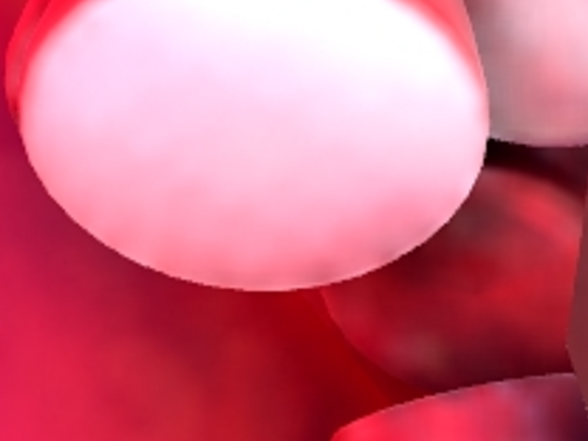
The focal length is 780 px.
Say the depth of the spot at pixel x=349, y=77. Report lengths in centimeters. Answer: 7.3
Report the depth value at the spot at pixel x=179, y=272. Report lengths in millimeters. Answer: 97
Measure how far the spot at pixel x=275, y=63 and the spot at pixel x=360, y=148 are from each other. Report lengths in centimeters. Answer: 1.4
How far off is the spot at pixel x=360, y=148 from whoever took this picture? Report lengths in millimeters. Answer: 80
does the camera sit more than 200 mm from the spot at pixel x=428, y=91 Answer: Nope.
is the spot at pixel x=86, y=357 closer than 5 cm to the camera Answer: Nope.
